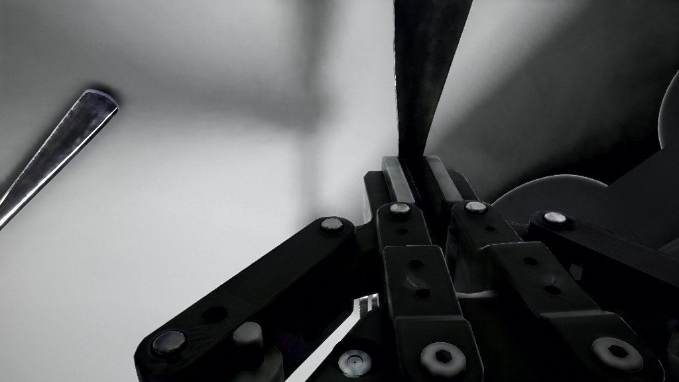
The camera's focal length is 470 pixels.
- Looking at this photo, what's the depth of pixel (248,299)? Tell me briefly.
- That's 3.6 inches.
- How far off is pixel (514,299) from whoever took this picture? Tell me briefly.
- 3.5 inches from the camera.
- Say the depth of pixel (652,174). Tell me briefly.
- 7.8 inches, roughly.
- Figure out whether pixel (523,201) or pixel (491,296) is nearer the camera. Tell me briefly.
- Closer: pixel (491,296)
- Can you tell how far pixel (241,306) is from the camera? Tell me briefly.
- Approximately 3.5 inches.
- Let me know the depth of pixel (668,278). Tell me briefly.
- The depth is 3.8 inches.
